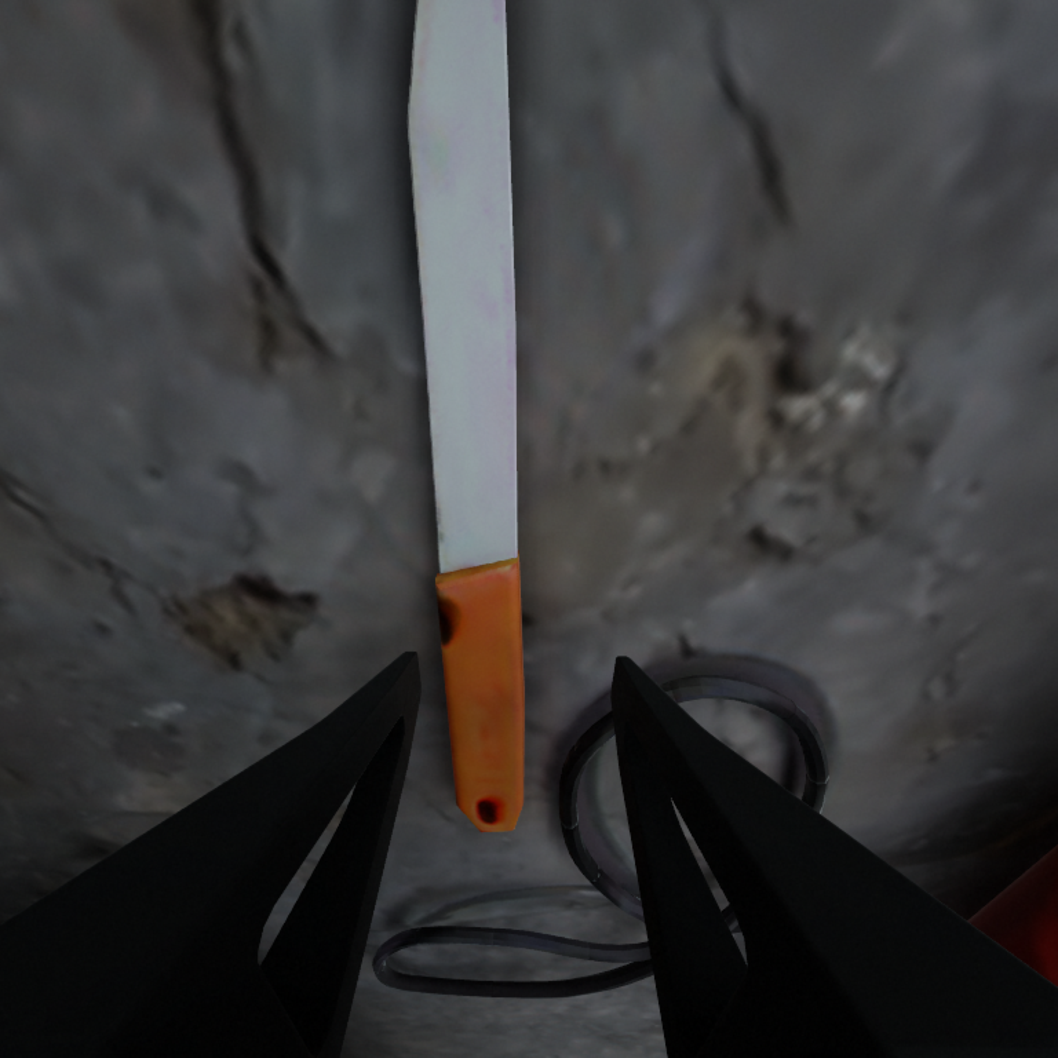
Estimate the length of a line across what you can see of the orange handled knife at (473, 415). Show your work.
Physical size: about 1.8 cm
Endpoints: (429, 417), (516, 414)
Apparent size = sqrt((516 - 429)^2 + (417 - 414)^2) = 87 px
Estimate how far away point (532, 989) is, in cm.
19.8
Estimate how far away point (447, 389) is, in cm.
8.3
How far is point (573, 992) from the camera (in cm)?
19.3
